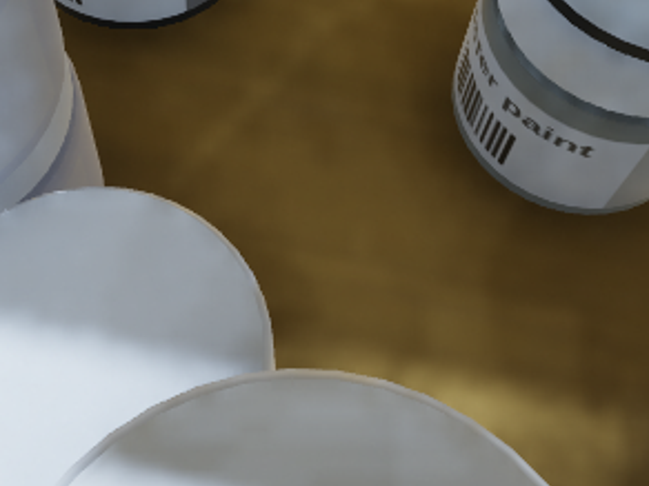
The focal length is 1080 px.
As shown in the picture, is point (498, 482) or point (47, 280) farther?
point (47, 280)

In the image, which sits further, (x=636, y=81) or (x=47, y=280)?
(x=636, y=81)

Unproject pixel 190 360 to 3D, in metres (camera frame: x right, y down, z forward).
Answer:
(-0.017, 0.015, 0.134)

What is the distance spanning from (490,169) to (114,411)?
0.097 metres

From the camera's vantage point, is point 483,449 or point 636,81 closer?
point 483,449

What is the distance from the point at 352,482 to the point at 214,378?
0.188ft

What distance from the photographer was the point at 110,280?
0.450ft

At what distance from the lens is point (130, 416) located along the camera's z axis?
0.429ft

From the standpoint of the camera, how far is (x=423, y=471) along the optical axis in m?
0.079

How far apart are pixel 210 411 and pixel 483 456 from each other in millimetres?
20

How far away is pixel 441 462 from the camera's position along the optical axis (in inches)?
3.11

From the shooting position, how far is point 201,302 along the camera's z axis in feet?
0.449

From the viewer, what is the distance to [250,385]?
0.081 meters

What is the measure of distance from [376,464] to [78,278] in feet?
0.226

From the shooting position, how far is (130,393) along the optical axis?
13.2 centimetres

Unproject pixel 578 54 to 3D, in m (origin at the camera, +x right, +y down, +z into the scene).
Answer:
(0.038, -0.028, 0.159)

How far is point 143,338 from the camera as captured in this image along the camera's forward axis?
0.441 feet
